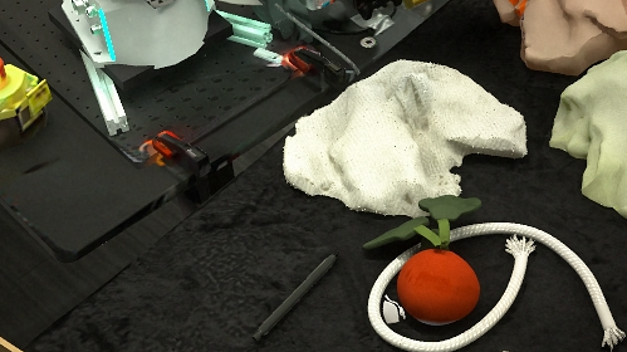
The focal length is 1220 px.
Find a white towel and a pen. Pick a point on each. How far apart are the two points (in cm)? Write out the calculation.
White towel: pixel (348, 150), depth: about 136.8 cm
Pen: pixel (310, 279), depth: about 128.9 cm
Gap across the image: about 14.8 cm
Depth gap = 136.8 - 128.9 = 7.9 cm
Straight-line distance = sqrt(gap across the image^2 + depth gap^2) = sqrt(14.8^2 + 7.9^2) = 16.8 cm
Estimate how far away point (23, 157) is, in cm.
156.2
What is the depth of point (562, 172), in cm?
136.9
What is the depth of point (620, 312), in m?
1.228
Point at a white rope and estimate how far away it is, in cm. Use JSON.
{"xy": [499, 228], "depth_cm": 130.8}
